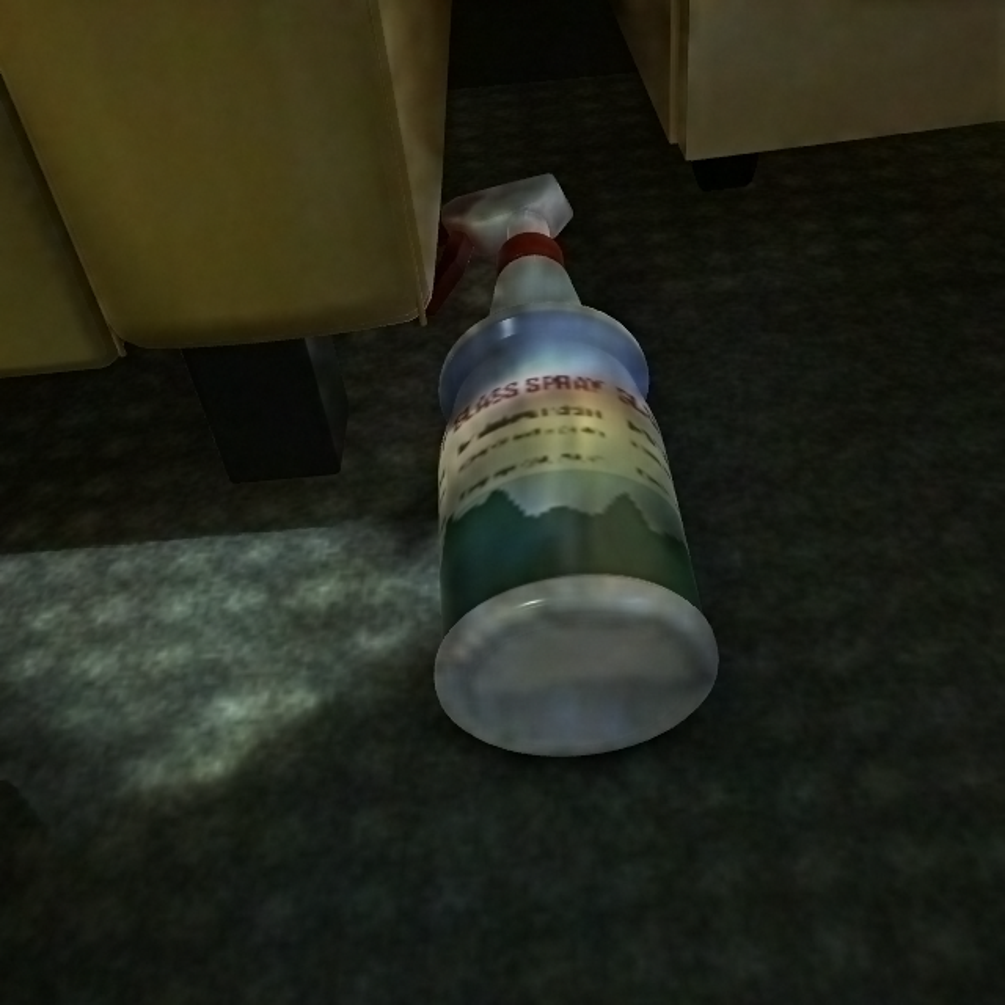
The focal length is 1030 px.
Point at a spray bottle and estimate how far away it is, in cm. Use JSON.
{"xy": [561, 572], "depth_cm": 29.4}
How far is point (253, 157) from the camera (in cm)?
28.2
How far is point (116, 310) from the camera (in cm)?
31.7
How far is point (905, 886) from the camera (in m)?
0.299
